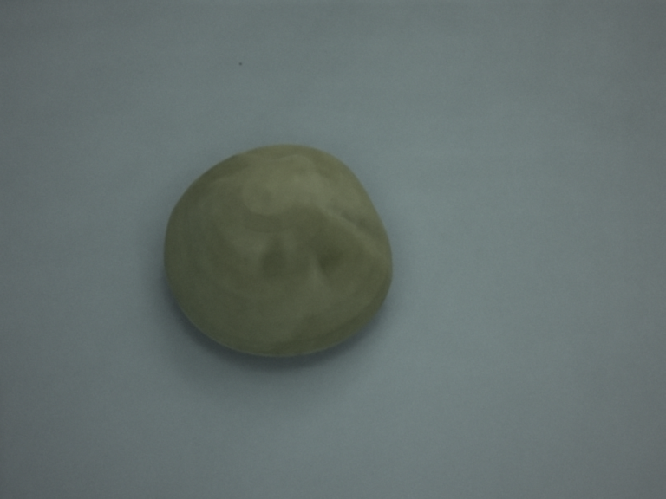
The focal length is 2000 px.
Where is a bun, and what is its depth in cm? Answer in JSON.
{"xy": [251, 215], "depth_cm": 51.7}
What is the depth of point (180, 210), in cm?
54.1
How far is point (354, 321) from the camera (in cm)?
53.6
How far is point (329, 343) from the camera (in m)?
0.537
